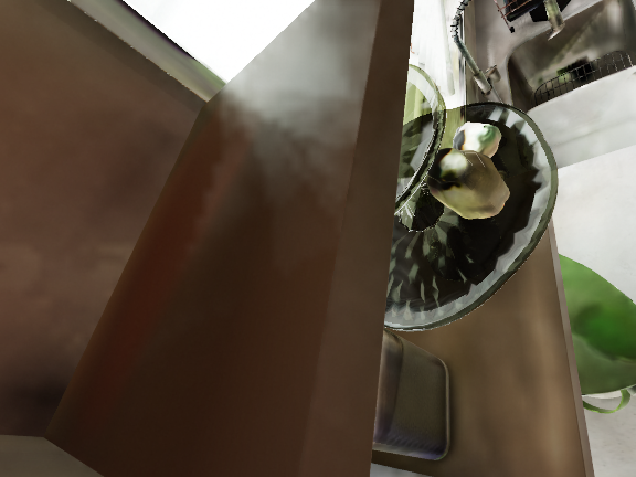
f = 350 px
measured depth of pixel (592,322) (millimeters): 576
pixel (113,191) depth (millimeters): 398
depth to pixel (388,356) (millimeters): 349
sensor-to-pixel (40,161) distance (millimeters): 363
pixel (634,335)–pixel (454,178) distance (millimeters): 504
